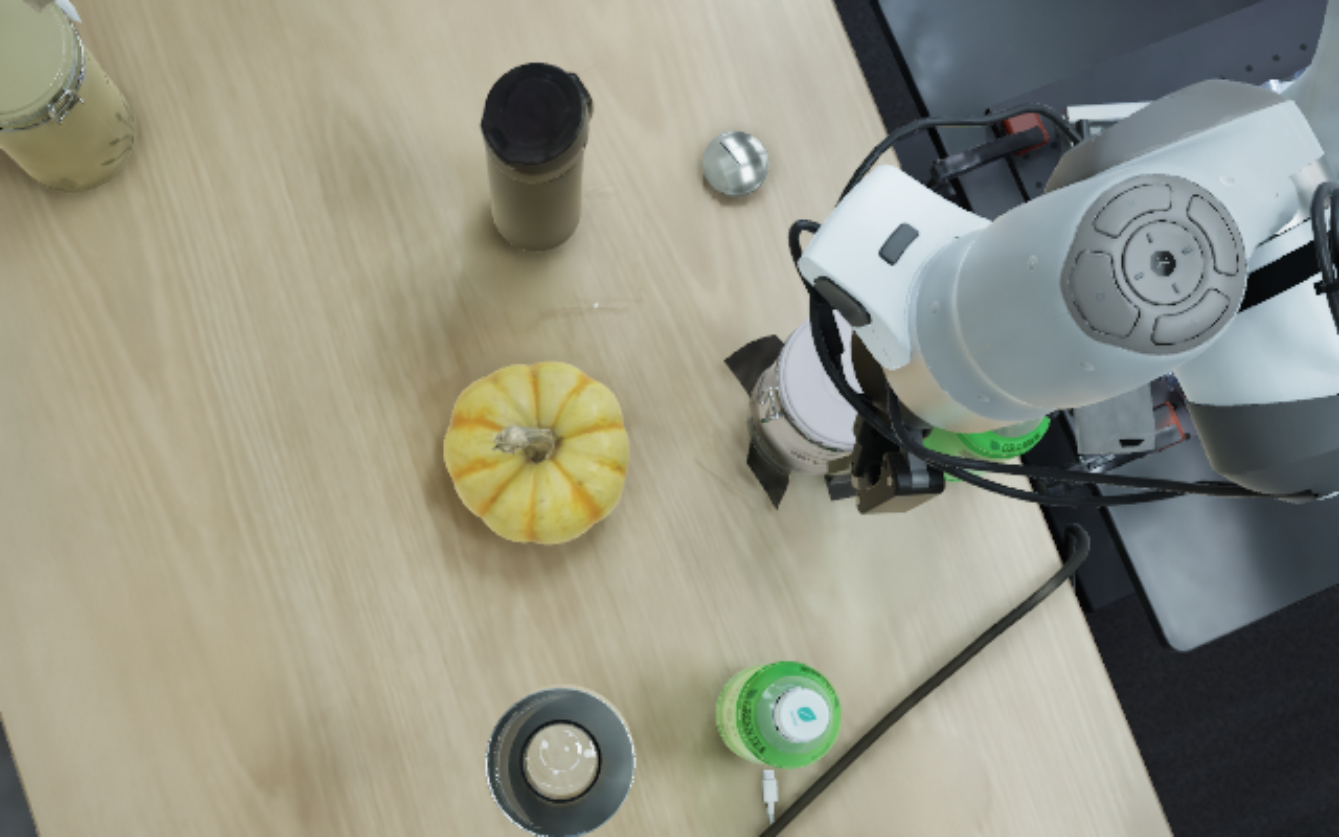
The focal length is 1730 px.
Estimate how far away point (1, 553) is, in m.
1.197
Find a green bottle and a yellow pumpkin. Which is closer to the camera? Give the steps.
Green bottle: at (752, 708), depth ≈ 105.5 cm
Yellow pumpkin: at (528, 467), depth ≈ 116.8 cm
Compare the depths: 105.5 < 116.8
Closer to the camera: green bottle
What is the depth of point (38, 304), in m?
1.226
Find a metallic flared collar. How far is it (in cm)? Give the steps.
Position in the image: (593, 804)
Endpoints: (485, 762), (633, 762)
Size in the image = 633 - 485 = 148 px
Actual size ≈ 8.2 cm
Depth = focal length · actual size / size in the image = 1730 · 8.2 / 148 = 95.9 cm
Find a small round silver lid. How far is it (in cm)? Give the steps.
Position in the image: (735, 172)
Endpoints: (702, 164), (769, 164)
Size in the image = 769 - 702 = 67 px
Actual size ≈ 4.9 cm
Depth = focal length · actual size / size in the image = 1730 · 4.9 / 67 = 126.5 cm
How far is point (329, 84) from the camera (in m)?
1.267
